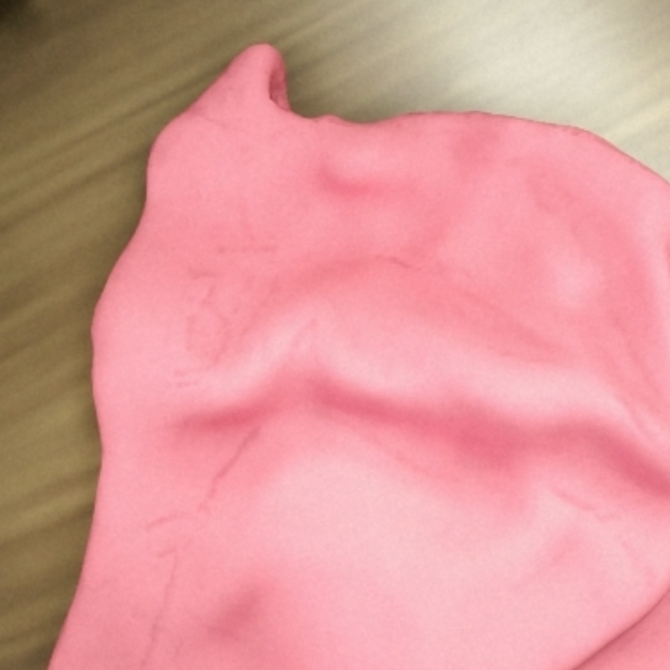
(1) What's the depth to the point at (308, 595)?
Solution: It's 29.0 cm away.
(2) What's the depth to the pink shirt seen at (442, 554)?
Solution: It's 28.6 cm away.
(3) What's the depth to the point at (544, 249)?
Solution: It's 29.6 cm away.
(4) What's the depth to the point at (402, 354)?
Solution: It's 27.9 cm away.
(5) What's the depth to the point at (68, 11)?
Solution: It's 34.3 cm away.
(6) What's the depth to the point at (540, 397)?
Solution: It's 26.7 cm away.
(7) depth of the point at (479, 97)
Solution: It's 33.7 cm away.
